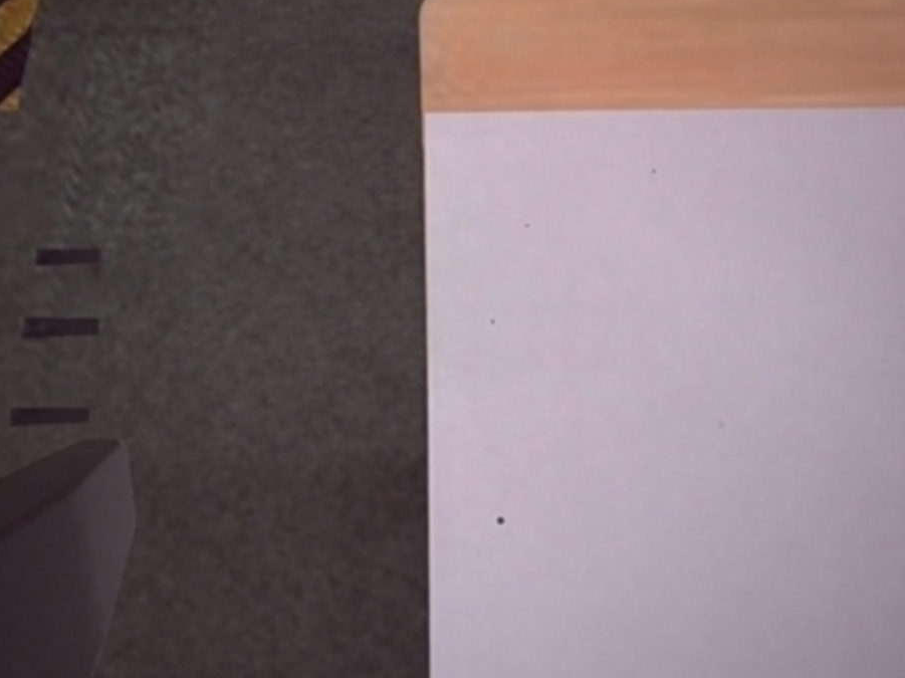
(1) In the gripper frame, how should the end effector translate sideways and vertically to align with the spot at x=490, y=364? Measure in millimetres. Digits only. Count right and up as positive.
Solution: (6, -107)
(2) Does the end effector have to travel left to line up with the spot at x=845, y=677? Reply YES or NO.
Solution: NO
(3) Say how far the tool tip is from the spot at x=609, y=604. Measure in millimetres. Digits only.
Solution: 279
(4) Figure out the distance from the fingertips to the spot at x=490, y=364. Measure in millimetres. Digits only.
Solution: 304
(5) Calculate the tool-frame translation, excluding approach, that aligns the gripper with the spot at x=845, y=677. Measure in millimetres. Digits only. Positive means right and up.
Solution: (119, -181)
